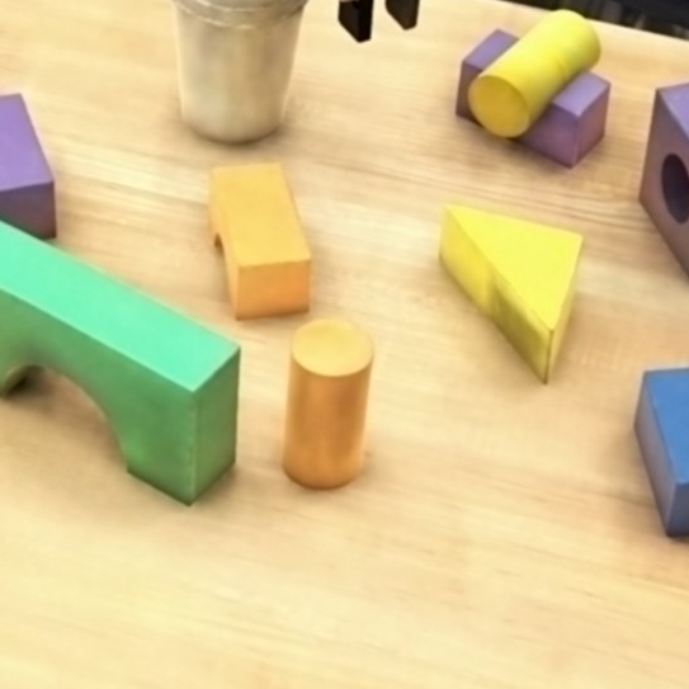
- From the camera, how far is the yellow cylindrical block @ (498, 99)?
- 1.40 m
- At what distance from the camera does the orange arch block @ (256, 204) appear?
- 1.33 m
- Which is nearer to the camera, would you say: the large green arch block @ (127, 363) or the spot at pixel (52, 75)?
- the large green arch block @ (127, 363)
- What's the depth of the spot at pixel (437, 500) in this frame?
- 1.24 m
